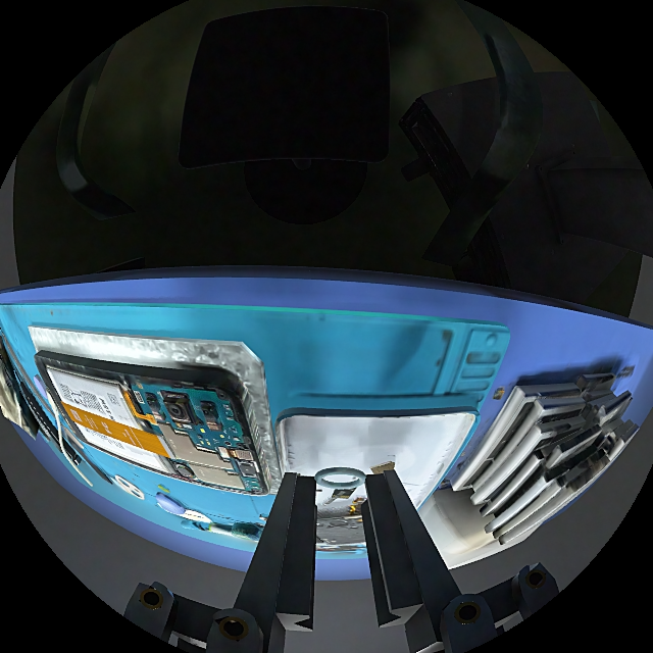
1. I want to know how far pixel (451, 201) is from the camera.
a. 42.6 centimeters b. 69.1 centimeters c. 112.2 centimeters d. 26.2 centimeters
a
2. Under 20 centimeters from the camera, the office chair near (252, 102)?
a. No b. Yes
a
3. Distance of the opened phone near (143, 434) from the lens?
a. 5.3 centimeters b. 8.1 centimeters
b
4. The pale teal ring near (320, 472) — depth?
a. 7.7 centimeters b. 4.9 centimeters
a
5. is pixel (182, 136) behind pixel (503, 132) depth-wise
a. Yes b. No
a
